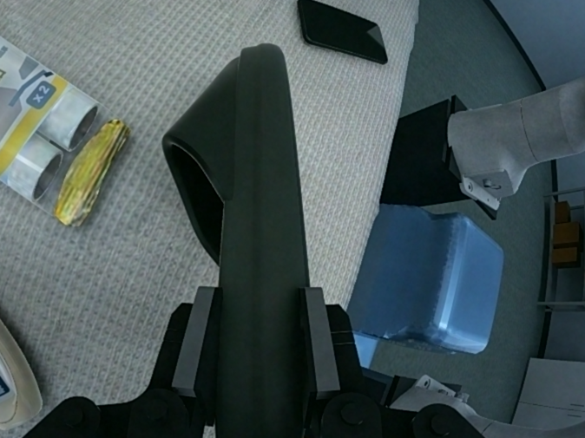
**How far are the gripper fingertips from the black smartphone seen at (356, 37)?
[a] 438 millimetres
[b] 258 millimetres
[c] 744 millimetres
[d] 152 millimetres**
[a] 438 millimetres

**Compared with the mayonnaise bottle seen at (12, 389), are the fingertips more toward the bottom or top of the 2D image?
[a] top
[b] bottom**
[a] top

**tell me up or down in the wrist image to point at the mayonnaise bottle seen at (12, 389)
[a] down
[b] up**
[a] down

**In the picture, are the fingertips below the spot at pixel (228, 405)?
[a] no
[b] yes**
[a] no

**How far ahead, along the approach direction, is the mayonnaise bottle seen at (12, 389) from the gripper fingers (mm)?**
10 millimetres

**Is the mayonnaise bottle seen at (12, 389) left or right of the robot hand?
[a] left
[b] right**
[a] left

